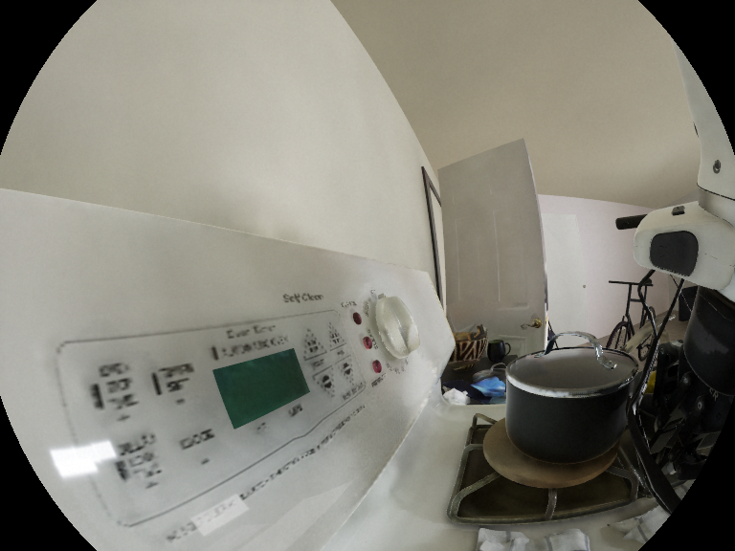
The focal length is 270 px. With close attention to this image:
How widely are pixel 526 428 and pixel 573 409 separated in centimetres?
5.6

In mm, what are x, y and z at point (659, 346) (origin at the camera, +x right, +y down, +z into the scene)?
(244, 60, 119)

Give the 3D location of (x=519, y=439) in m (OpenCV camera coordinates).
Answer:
(0.162, 0.175, 0.214)

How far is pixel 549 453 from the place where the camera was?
0.176 meters

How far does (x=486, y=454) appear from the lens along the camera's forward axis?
0.236m

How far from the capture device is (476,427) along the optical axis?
14.35 inches

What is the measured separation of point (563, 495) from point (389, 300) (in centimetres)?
31.0

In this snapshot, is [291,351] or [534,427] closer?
[291,351]

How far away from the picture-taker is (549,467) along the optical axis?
0.176 metres

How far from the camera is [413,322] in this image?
0.208 meters

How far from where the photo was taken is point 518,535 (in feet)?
0.436

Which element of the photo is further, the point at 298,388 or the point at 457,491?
the point at 457,491

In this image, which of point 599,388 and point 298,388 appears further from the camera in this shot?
point 599,388

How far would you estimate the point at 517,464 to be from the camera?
201 millimetres

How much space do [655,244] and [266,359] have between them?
0.652 feet

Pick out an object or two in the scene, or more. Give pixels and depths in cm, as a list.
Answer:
- blue cloth [490,385]: 88.0 cm
- black cooking pot [605,415]: 15.0 cm
- oven knob [399,342]: 19.8 cm
- glass pot lid [559,372]: 21.0 cm
- stove grate [553,495]: 14.3 cm

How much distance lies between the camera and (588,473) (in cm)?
14.2

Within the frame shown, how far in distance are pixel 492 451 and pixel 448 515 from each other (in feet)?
0.297
